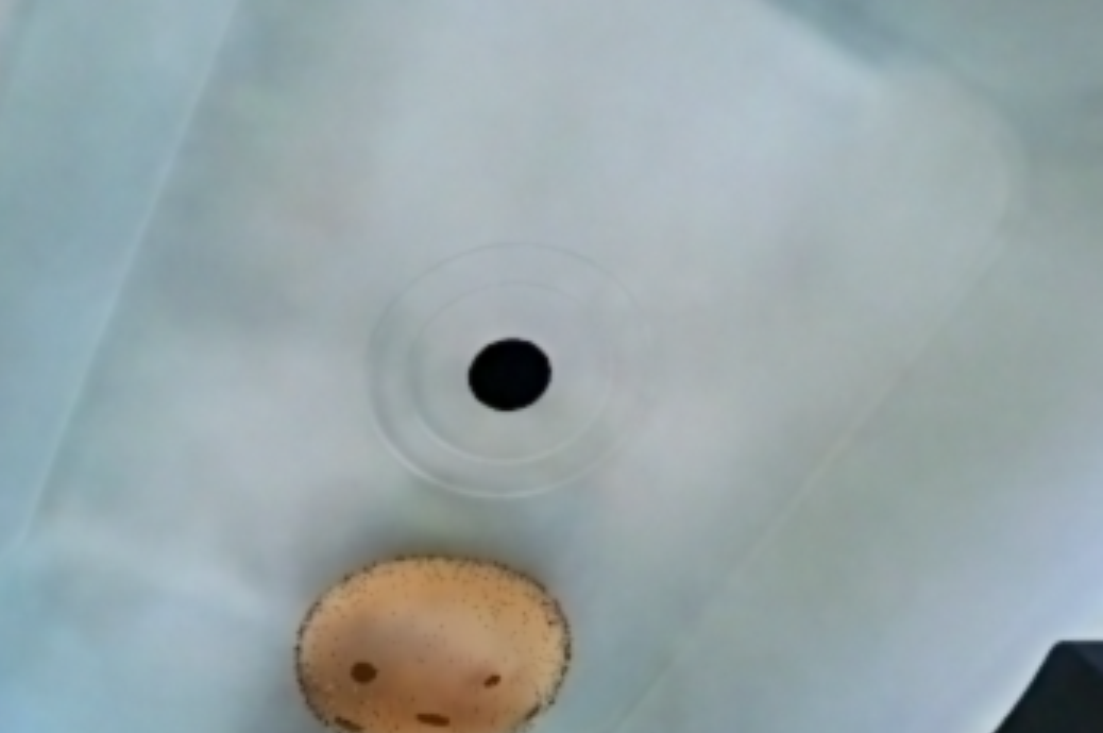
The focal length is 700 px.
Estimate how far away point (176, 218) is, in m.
0.134
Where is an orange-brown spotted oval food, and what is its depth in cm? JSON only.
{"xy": [441, 645], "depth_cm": 13.6}
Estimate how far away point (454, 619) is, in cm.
13.9
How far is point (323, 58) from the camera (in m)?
0.126
